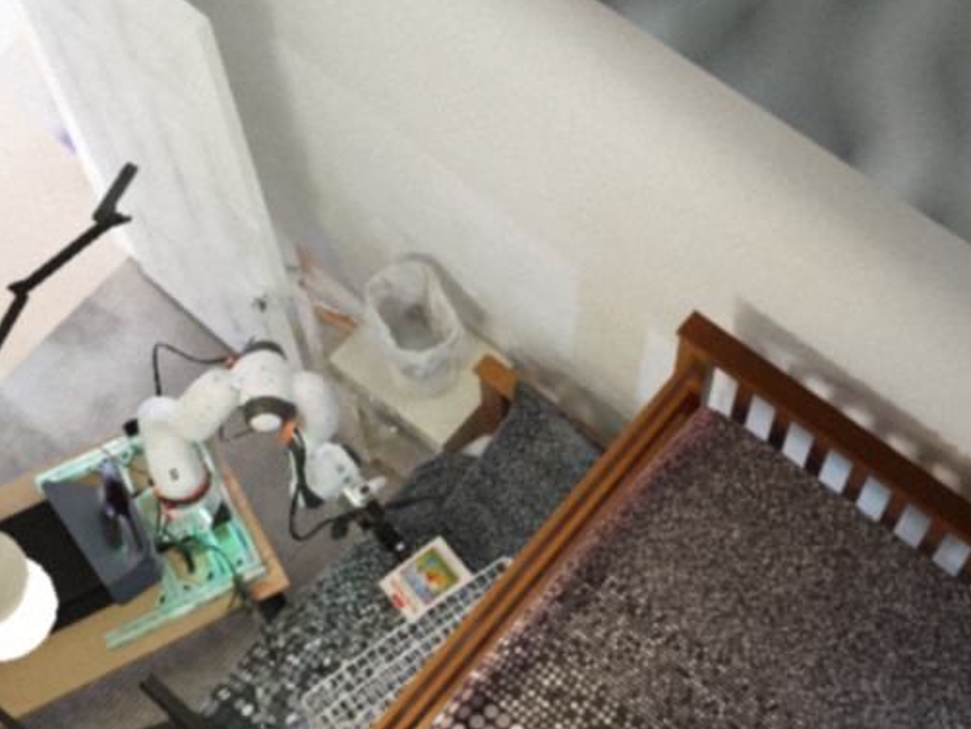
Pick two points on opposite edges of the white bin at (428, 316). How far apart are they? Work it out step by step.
Actual size ≈ 20.9 cm
Edges: (379, 345), (452, 309)
Size in pixels = sqrt((452 - 379)^2 + (345 - 309)^2) = 81 px
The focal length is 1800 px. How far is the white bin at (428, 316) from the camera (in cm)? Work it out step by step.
Distance = focal length * actual size / size in pixels = 1800 * 20.9 / 81 = 464.4 cm
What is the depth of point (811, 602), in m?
3.503
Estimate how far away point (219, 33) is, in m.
4.452
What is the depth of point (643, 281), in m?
3.890
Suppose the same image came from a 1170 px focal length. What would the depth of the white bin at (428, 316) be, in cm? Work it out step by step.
Distance = focal length * actual size / size in pixels = 1170 * 20.9 / 81 = 301.9 cm
